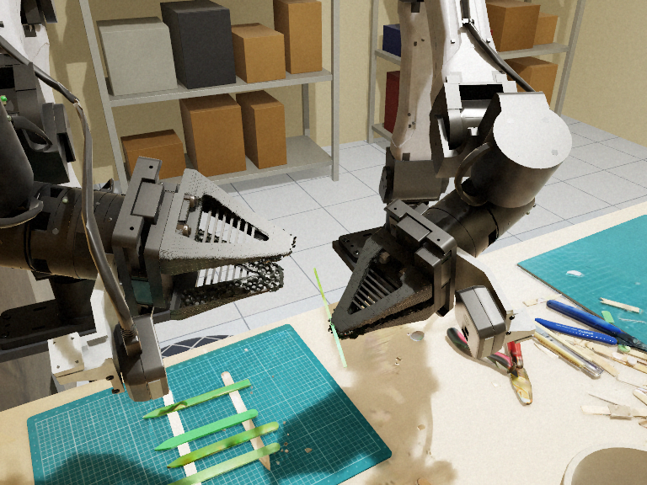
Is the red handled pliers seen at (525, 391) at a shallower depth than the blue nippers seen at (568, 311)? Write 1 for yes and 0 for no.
1
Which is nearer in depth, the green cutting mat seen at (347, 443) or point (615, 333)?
green cutting mat seen at (347, 443)
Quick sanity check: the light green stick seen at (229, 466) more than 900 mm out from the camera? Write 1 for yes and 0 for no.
0
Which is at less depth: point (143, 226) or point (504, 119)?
point (143, 226)
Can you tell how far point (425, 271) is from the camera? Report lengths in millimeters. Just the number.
411
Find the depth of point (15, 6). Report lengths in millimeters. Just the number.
441
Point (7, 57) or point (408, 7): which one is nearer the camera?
point (7, 57)
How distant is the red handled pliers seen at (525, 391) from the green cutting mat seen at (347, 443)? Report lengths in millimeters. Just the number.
197
